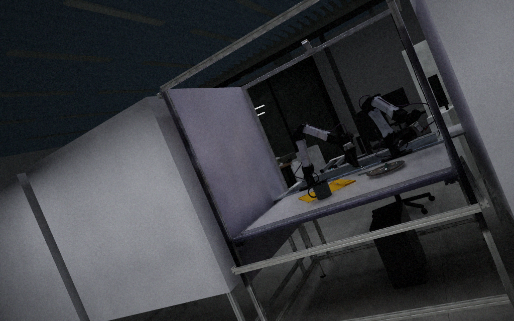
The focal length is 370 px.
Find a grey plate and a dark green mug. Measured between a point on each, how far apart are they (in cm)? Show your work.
Grey plate: pixel (377, 171), depth ~ 213.7 cm
Dark green mug: pixel (321, 189), depth ~ 203.2 cm
Gap across the image ~ 35.6 cm
Depth gap = 213.7 - 203.2 = 10.5 cm
Distance = sqrt(gap across the image**2 + depth gap**2) = sqrt(35.6**2 + 10.5**2) = 37.1 cm
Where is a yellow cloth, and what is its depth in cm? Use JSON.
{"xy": [340, 182], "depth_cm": 227.7}
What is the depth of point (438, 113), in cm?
153.6
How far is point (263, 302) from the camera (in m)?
3.010
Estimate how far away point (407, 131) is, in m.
2.096
